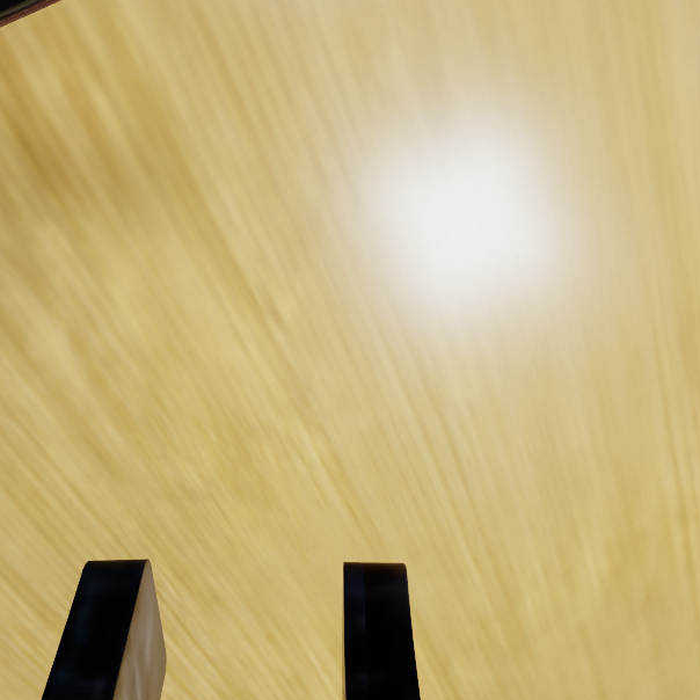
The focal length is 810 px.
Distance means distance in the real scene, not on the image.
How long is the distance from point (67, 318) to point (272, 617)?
20.3 centimetres

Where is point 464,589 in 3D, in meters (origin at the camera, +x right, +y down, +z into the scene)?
(0.061, 0.129, 0.438)

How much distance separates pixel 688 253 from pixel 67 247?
0.251 m

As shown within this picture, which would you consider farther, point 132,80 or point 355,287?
point 355,287

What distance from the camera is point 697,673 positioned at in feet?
1.717

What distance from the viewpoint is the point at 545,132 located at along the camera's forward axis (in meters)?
0.301

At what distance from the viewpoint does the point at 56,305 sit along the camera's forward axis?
0.304 meters

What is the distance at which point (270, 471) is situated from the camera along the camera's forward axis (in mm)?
368

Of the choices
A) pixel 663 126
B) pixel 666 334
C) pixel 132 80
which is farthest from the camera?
pixel 666 334

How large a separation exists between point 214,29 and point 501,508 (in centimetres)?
26.4

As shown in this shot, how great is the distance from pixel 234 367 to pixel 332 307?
48 millimetres

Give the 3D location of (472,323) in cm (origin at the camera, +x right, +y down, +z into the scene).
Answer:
(5.2, -1.1, 34.3)

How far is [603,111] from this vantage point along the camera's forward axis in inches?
11.83

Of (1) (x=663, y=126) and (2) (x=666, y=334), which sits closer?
(1) (x=663, y=126)

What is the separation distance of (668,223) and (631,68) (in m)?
0.069

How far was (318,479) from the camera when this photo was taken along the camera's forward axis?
37.6 cm

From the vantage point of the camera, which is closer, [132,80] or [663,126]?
[132,80]

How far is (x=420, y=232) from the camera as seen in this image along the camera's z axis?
0.314 m

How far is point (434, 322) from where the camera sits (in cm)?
33.9

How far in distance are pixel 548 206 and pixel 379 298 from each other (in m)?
0.075

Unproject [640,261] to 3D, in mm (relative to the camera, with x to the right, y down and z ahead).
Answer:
(121, -37, 340)

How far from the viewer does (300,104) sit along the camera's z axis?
0.279 metres

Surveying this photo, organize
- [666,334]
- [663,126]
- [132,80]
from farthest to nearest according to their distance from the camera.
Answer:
[666,334] > [663,126] > [132,80]
